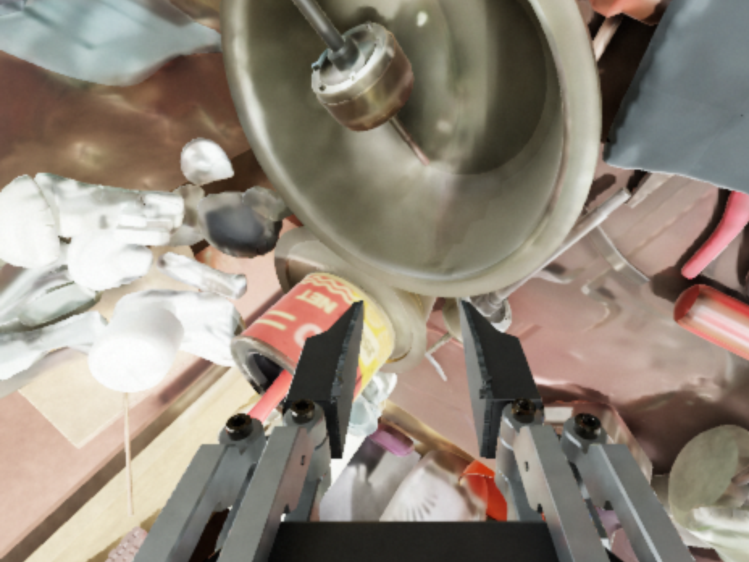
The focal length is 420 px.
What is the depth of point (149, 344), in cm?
24.1
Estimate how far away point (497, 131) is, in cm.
23.4
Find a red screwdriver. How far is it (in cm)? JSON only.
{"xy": [743, 339], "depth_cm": 20.5}
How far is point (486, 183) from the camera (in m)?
0.25
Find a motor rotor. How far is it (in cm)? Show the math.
Position in the image: (362, 88)
Endpoints: (313, 72), (395, 38)
Size in the image = √((395 - 313)² + (72 - 38)²) = 89 px
Real size ≈ 4.4 cm
Distance = focal length × real size / size in the image = 420 × 4.4 / 89 = 20.8 cm
